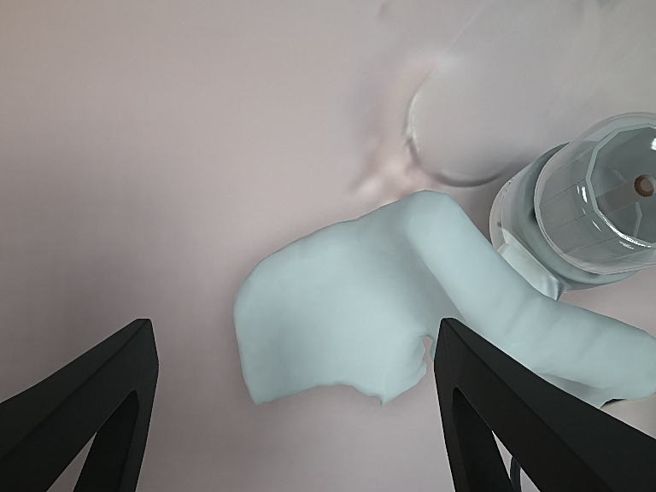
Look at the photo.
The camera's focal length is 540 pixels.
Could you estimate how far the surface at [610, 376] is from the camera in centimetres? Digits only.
17.1

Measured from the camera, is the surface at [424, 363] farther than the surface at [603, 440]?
yes

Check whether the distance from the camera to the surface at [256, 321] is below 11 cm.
no

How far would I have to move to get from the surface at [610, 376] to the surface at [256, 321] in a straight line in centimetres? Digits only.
12.1

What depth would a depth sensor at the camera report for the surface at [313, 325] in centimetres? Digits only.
20.6

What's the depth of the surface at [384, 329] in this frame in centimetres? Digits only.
20.3

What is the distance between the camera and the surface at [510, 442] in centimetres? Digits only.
8.0

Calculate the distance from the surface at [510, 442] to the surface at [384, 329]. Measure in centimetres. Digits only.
12.4

